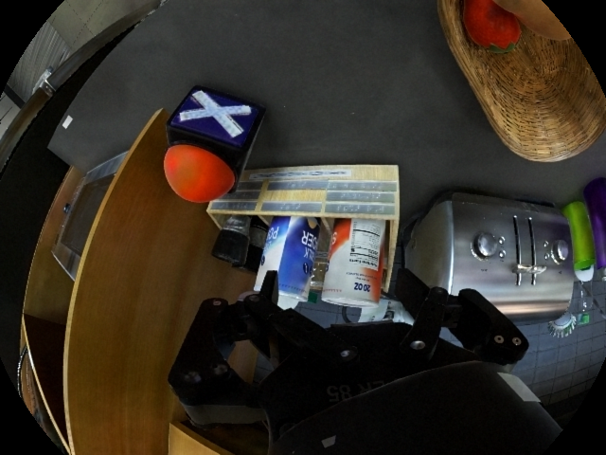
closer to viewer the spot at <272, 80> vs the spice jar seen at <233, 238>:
the spot at <272, 80>
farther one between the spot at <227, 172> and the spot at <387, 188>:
the spot at <387, 188>
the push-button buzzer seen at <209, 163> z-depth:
207 mm
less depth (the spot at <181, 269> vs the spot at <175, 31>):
the spot at <175, 31>
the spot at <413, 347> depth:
63 mm
